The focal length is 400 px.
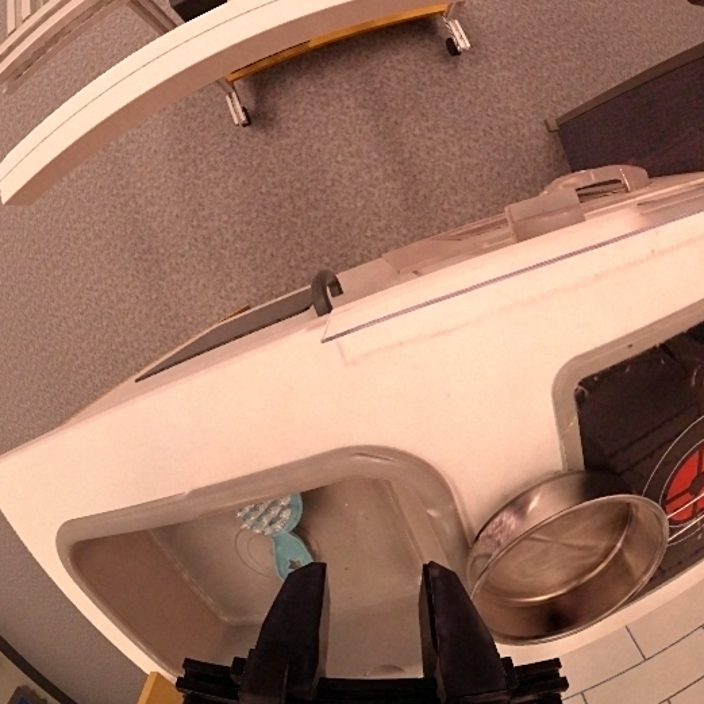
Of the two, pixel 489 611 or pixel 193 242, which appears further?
pixel 193 242

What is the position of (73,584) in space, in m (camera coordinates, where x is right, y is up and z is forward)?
(-0.194, -0.159, 0.193)

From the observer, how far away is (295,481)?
151 millimetres

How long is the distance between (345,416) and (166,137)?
82.2 cm

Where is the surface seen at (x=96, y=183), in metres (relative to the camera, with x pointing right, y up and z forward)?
(-0.586, 0.380, 0.718)

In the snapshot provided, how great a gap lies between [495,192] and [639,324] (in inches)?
26.36

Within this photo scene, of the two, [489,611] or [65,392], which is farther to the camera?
[65,392]

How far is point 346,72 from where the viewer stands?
2.132 feet

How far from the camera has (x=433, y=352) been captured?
14.0 centimetres

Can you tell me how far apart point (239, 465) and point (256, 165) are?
0.705 meters

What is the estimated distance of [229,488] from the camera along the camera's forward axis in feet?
0.508

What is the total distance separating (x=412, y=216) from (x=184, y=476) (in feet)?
2.225

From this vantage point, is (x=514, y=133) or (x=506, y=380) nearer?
(x=506, y=380)

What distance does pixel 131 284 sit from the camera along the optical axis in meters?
0.782

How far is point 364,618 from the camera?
247 mm

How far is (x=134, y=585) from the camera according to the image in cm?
21.9

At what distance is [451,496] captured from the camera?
15.4cm
